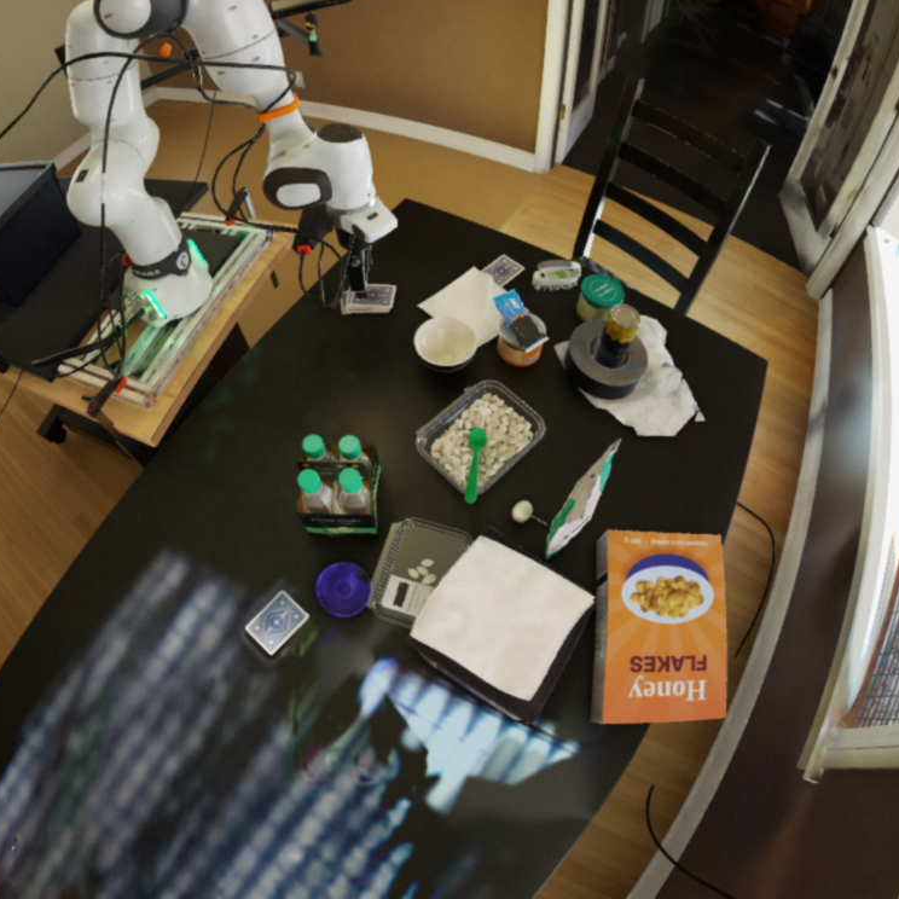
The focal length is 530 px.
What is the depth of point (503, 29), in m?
1.894
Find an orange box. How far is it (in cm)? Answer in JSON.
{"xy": [673, 621], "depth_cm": 67.0}
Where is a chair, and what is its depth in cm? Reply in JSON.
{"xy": [706, 261], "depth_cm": 115.5}
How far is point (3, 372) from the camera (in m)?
1.032
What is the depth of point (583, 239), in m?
1.448
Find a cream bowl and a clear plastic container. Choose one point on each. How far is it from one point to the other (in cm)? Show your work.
Cream bowl: pixel (430, 342), depth: about 97.8 cm
Clear plastic container: pixel (463, 402), depth: about 87.4 cm
Offset across the image: about 12.8 cm
Depth offset = 97.8 - 87.4 = 10.4 cm
Straight-line distance = sqrt(offset across the image^2 + depth offset^2) = sqrt(12.8^2 + 10.4^2) = 16.5 cm
